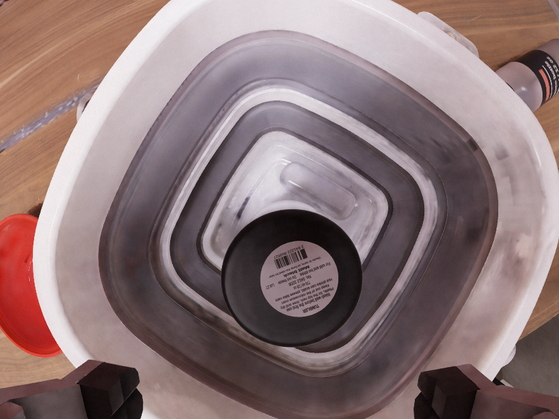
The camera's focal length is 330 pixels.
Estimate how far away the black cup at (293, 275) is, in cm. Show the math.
Physical span: about 6.9 cm
Opposite edges: (249, 334), (333, 222)
Span in the image = sqrt((333 - 249)^2 + (334 - 222)^2) = 140 px
Depth = focal length * physical span / span in the image = 330 * 6.9 / 140 = 16.3 cm
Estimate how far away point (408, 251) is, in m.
0.25
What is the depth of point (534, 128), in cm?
12.6
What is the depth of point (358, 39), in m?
0.15
